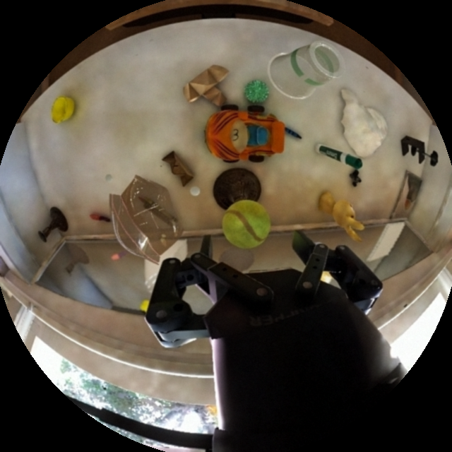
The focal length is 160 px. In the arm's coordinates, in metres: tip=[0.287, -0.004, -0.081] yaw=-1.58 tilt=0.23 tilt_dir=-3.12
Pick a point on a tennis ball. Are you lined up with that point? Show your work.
Tennis ball: pixel (238, 227)
Going straight down, the gripper lands at: (250, 228)
Offset right in the image ≈ -0.014 m
Offset up in the image ≈ 0.000 m
Image right, in the arm's axes = (cos(yaw), sin(yaw)) = (cos(-1.58), sin(-1.58)) = (-0.009, -1.000)
Image up, in the arm's axes = (-sin(yaw), cos(yaw)) = (1.000, -0.009)
Move = offset right × image right + offset up × image up = -0.014 × (-0.009, -1.000) + 0.000 × (1.000, -0.009) = (0.000, 0.014) m
Goal = tip + move = (0.287, -0.004) + (0.000, 0.014) = (0.287, 0.010) m
Distance to move = √(0.000² + 0.014²) = 0.014 m
Lined up (within 0.02 m)? 0.014 < 0.02, so yes
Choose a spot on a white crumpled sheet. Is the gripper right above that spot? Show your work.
White crumpled sheet: pixel (357, 121)
Going straight down, the gripper lands at: (250, 228)
Offset right in the image ≈ 0.222 m
Offset up in the image ≈ 0.150 m
Image right, in the arm's axes = (cos(yaw), sin(yaw)) = (cos(-1.58), sin(-1.58)) = (-0.009, -1.000)
Image up, in the arm's axes = (-sin(yaw), cos(yaw)) = (1.000, -0.009)
Move = offset right × image right + offset up × image up = 0.222 × (-0.009, -1.000) + 0.150 × (1.000, -0.009) = (0.148, -0.223) m
Goal = tip + move = (0.287, -0.004) + (0.148, -0.223) = (0.435, -0.227) m
Distance to move = √(0.148² + (-0.223)²) = 0.268 m
Lined up (within 0.02 m)? 0.268 ≥ 0.02, so no
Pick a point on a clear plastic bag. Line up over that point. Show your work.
Clear plastic bag: pixel (154, 210)
Going straight down, the gripper lands at: (250, 228)
Offset right in the image ≈ -0.147 m
Offset up in the image ≈ -0.013 m (measured in the arm's xy plane; from this camera angle, the point appears above the landing spot)
Image right, in the arm's axes = (cos(yaw), sin(yaw)) = (cos(-1.58), sin(-1.58)) = (-0.009, -1.000)
Image up, in the arm's axes = (-sin(yaw), cos(yaw)) = (1.000, -0.009)
Move = offset right × image right + offset up × image up = -0.147 × (-0.009, -1.000) + (-0.013) × (1.000, -0.009) = (-0.012, 0.147) m
Goal = tip + move = (0.287, -0.004) + (-0.012, 0.147) = (0.275, 0.143) m
Distance to move = √((-0.012)² + 0.147²) = 0.147 m
Lined up before moving (within 0.02 m)? 0.147 ≥ 0.02, so no
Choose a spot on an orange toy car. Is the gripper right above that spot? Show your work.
Orange toy car: pixel (254, 138)
Going straight down, the gripper lands at: (250, 228)
Offset right in the image ≈ 0.022 m
Offset up in the image ≈ 0.090 m
Image right, in the arm's axes = (cos(yaw), sin(yaw)) = (cos(-1.58), sin(-1.58)) = (-0.009, -1.000)
Image up, in the arm's axes = (-sin(yaw), cos(yaw)) = (1.000, -0.009)
Move = offset right × image right + offset up × image up = 0.022 × (-0.009, -1.000) + 0.090 × (1.000, -0.009) = (0.090, -0.023) m
Goal = tip + move = (0.287, -0.004) + (0.090, -0.023) = (0.377, -0.027) m
Distance to move = √(0.090² + (-0.023)²) = 0.093 m
Lined up (within 0.02 m)? 0.093 ≥ 0.02, so no
